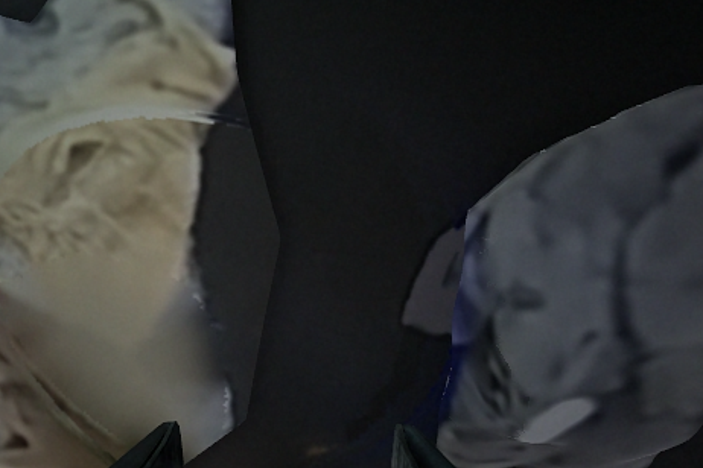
What depth would a depth sensor at the camera report for the grey cloth at [577, 289] in mm?
157 millimetres

In this image, is the surface at [154, 421] less than 200 millimetres from the tips of the fingers? Return a boolean.
true

Relative to my fingertips, how far to the side is the grey cloth at [577, 289] in mm?
101 millimetres to the right

In this wrist-cam shot, is the surface at [247, 152] on the left or the right side of the fingers?
left

